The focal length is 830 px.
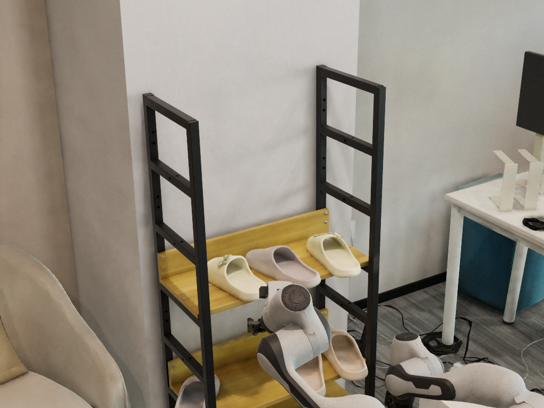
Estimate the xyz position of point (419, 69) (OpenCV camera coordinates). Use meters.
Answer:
(0.629, -0.572, 3.529)

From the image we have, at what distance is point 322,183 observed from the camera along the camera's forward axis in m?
2.584

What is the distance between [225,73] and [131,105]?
288mm

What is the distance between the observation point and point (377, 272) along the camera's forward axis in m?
2.462

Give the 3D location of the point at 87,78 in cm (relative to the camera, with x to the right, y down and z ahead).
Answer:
(-54.4, -37.0, 243.6)

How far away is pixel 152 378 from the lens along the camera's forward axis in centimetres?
255.0

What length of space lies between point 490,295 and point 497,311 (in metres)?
0.078

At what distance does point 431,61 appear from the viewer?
11.643 feet

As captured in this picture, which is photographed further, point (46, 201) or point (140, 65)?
point (46, 201)

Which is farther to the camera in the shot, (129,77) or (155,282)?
(155,282)

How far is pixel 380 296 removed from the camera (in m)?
3.877

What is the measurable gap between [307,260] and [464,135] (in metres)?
1.618

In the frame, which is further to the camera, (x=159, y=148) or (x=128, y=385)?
(x=128, y=385)

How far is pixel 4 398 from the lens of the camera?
2.546 m

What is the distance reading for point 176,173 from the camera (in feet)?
7.045

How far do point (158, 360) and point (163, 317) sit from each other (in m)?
0.176

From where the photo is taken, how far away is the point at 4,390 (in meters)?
2.592
